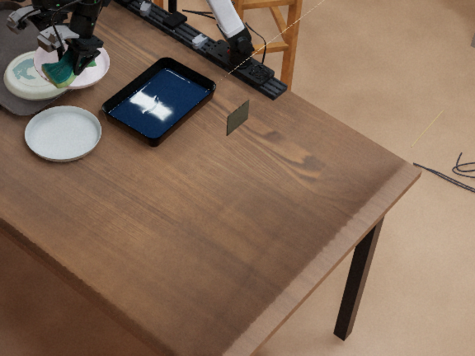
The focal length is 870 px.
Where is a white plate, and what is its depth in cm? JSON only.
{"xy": [60, 124], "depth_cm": 219.3}
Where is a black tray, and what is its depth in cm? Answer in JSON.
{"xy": [167, 84], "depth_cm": 232.9}
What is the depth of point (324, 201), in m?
2.138
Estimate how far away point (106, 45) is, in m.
2.416
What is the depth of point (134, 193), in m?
2.085
